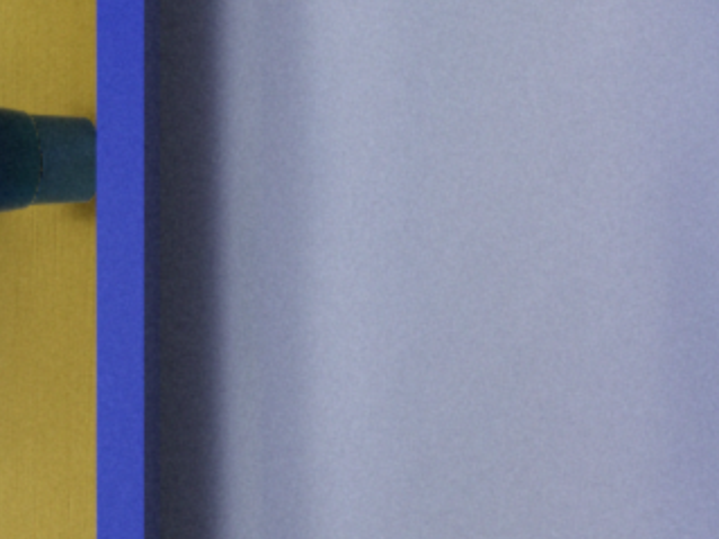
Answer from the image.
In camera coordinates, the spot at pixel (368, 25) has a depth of 7 cm.
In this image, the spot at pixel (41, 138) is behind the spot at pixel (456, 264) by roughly 52 cm.
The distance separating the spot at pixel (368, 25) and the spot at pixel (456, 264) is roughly 1 cm.
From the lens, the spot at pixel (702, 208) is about 7 cm away.
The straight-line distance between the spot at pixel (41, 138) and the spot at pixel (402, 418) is 53 cm.
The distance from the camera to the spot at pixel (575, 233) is 7 cm.
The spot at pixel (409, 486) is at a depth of 7 cm.
